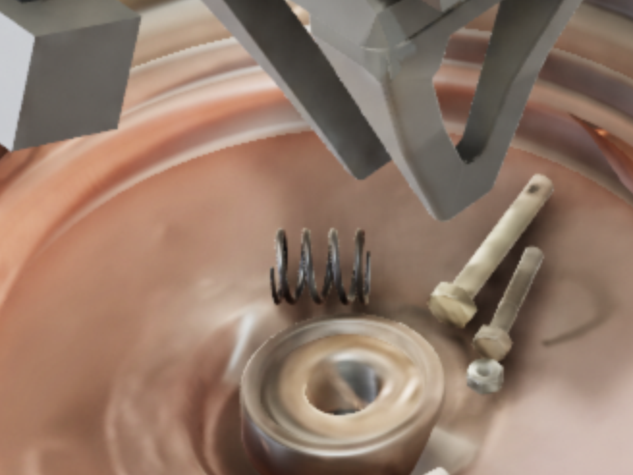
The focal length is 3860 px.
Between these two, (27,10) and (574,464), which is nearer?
(27,10)

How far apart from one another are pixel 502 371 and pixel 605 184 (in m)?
0.06

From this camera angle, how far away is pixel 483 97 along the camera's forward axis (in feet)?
2.48

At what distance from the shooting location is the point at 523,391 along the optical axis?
831 mm

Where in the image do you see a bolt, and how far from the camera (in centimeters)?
(483, 263), 84.9 centimeters

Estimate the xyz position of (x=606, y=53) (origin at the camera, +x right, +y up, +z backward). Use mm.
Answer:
(66, 42, -874)

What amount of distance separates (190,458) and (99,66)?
18.4cm

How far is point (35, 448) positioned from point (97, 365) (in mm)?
28

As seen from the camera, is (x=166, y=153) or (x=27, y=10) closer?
(x=27, y=10)

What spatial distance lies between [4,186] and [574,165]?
0.423ft

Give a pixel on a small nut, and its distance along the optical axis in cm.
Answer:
[489,379], 82.8 cm

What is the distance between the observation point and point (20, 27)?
2.125 ft

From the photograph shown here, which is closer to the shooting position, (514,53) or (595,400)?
(514,53)

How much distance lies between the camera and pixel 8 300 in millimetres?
858

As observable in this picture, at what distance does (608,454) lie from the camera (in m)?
0.81

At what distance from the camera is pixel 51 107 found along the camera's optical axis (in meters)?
0.66

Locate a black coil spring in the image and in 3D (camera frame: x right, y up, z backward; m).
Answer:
[357, 275], at (0.009, -0.008, -0.842)

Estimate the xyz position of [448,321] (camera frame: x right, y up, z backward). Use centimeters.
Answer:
(2.9, -1.8, -84.6)

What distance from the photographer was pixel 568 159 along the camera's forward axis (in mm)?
876

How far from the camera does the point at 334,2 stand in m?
0.70
